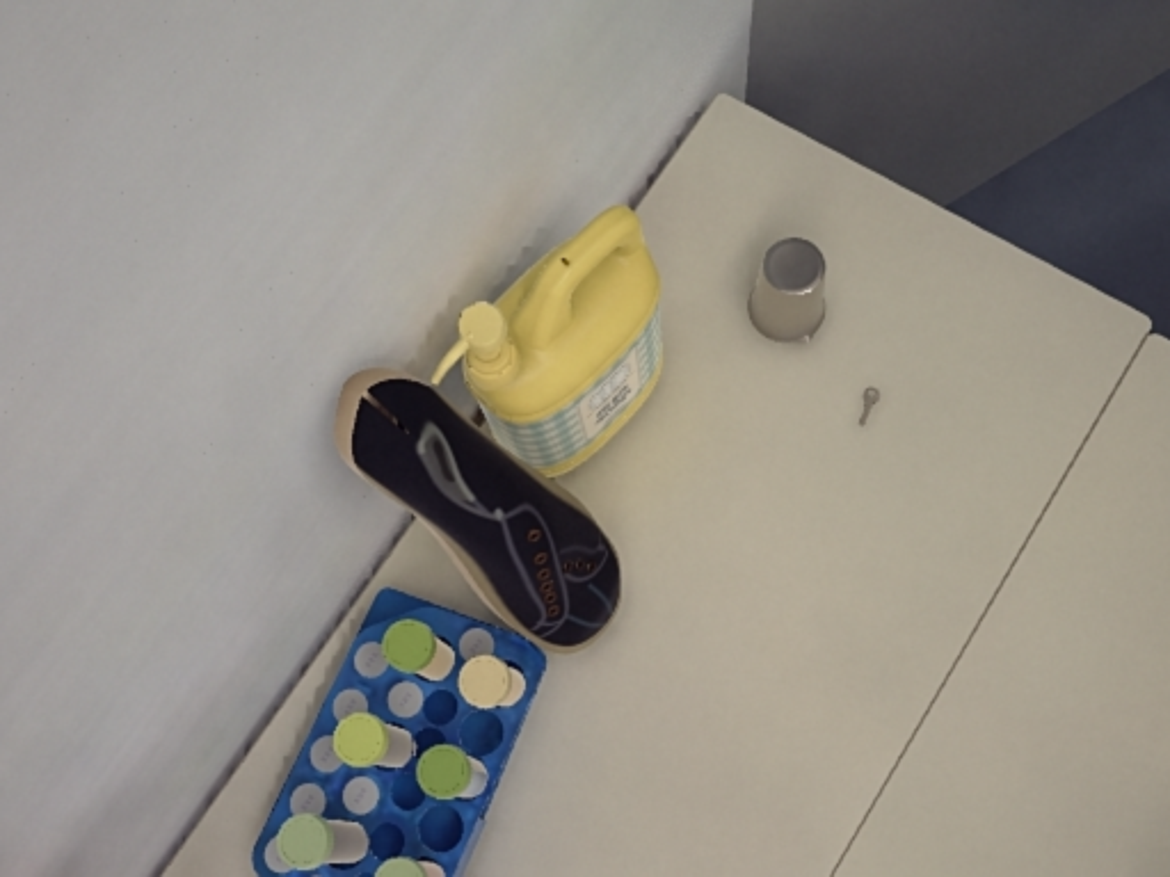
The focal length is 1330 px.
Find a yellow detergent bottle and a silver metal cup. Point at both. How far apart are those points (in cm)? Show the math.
Yellow detergent bottle: pixel (563, 334), depth ≈ 85.1 cm
Silver metal cup: pixel (784, 284), depth ≈ 96.4 cm
Gap in the image plane ≈ 16.5 cm
Depth gap = 96.4 - 85.1 = 11.3 cm
Straight-line distance = sqrt(gap in the image plane^2 + depth gap^2) = sqrt(16.5^2 + 11.3^2) = 20.0 cm
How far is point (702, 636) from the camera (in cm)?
97.4
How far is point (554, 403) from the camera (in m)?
0.862
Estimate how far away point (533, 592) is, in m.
0.863
